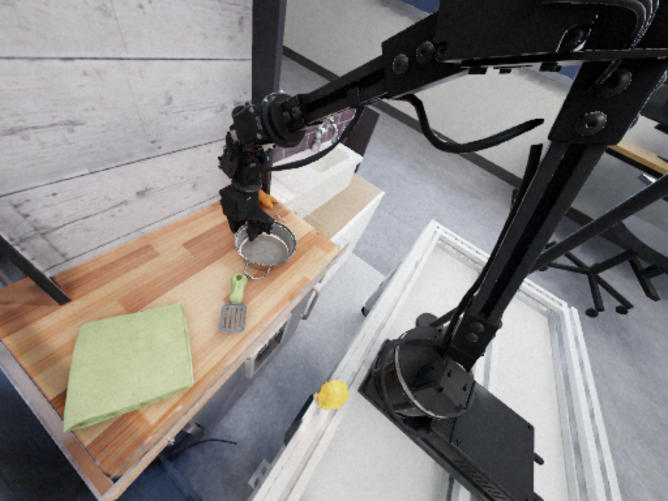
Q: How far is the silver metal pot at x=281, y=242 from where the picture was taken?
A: 431 mm
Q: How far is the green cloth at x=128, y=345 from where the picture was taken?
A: 265 mm
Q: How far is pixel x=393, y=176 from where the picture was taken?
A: 1907 mm
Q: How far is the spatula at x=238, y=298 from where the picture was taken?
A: 328 mm
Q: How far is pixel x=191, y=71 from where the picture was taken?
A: 281 mm
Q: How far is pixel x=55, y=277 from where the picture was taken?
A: 294 mm
